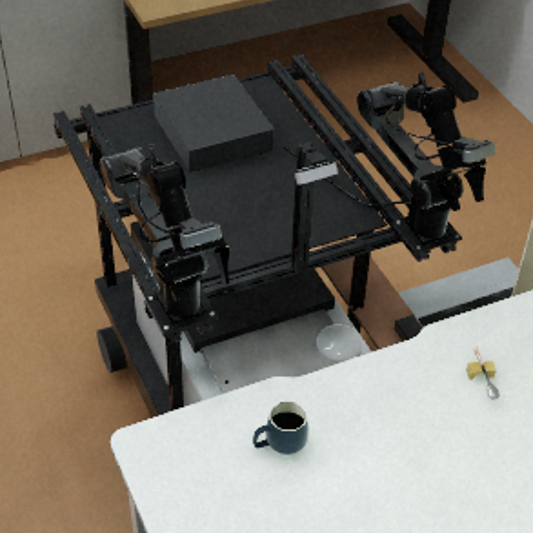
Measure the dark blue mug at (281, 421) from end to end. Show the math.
Real size ≈ 10.9 cm
Edges: (281, 402), (281, 454)
Size in pixels = 454 - 402 = 52 px
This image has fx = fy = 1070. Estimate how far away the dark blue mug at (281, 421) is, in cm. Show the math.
Depth = focal length · real size / size in pixels = 1070 · 10.9 / 52 = 224.3 cm
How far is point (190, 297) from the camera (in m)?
2.209
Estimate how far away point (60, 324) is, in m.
3.476
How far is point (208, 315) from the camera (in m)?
2.264
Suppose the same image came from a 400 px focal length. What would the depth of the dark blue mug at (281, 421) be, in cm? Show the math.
Depth = focal length · real size / size in pixels = 400 · 10.9 / 52 = 83.8 cm
